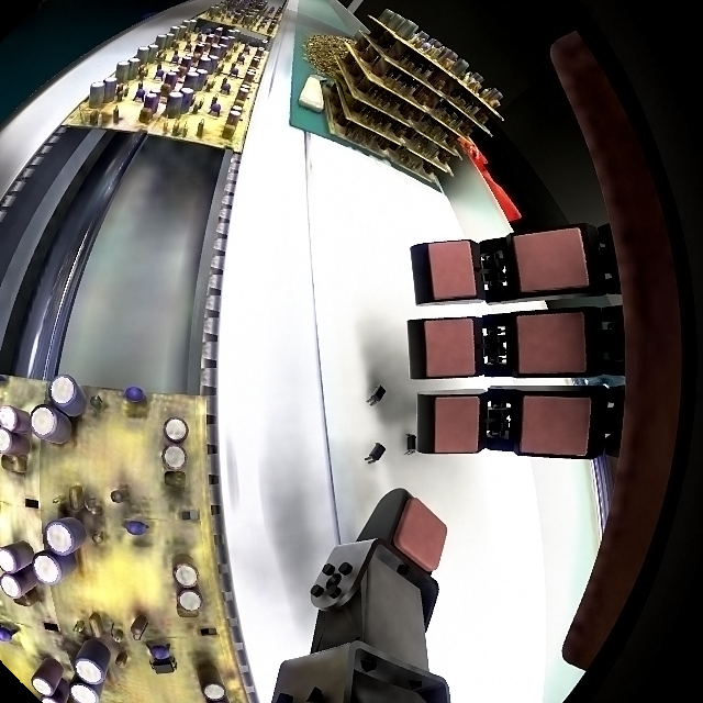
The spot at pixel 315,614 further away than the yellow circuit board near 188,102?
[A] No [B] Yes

A

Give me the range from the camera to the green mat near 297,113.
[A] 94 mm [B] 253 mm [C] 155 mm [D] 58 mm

B

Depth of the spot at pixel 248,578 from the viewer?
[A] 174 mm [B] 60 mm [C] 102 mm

C

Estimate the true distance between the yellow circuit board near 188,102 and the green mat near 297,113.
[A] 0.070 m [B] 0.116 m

B

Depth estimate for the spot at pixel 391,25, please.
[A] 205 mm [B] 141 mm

A

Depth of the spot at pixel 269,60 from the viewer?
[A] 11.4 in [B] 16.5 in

A

